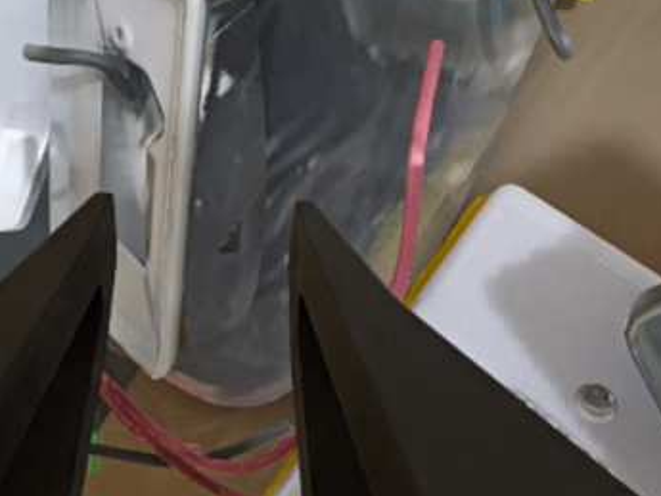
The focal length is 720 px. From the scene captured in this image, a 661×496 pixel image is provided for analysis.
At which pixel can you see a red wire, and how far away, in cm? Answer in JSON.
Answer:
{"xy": [412, 213], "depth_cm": 14.5}

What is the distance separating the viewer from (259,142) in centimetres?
22.7

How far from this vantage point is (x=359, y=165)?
0.178 meters

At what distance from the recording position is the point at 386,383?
0.069 meters

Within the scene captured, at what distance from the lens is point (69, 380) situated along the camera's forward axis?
0.100 meters

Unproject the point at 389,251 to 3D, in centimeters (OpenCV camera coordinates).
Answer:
(1.4, 0.0, 18.7)

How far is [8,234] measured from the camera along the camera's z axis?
0.931 feet

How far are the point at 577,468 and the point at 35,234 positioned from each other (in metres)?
0.256

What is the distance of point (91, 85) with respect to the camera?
192 mm

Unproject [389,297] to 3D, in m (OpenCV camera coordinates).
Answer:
(0.006, 0.005, 0.085)

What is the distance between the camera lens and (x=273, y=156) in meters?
0.178

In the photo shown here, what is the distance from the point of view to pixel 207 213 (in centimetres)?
23.3

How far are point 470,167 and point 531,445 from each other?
5.21 inches

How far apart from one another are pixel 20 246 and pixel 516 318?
0.212m
